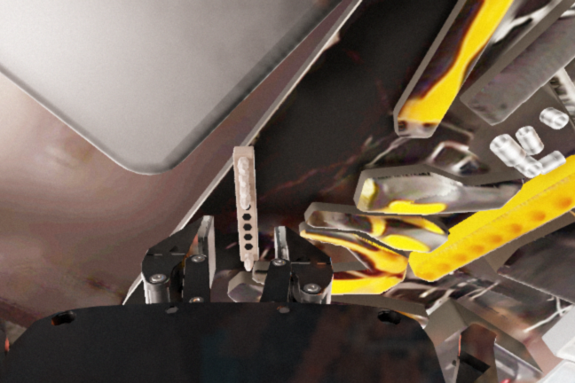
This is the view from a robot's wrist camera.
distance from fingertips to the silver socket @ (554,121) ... 190mm.
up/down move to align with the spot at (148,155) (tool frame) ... Down by 57mm.
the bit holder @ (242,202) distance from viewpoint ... 243mm.
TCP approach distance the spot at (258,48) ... 383mm.
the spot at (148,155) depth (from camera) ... 593mm.
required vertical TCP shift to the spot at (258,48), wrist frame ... Up by 89mm.
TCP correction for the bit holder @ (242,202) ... Left by 3mm, then up by 1mm.
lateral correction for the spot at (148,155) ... Left.
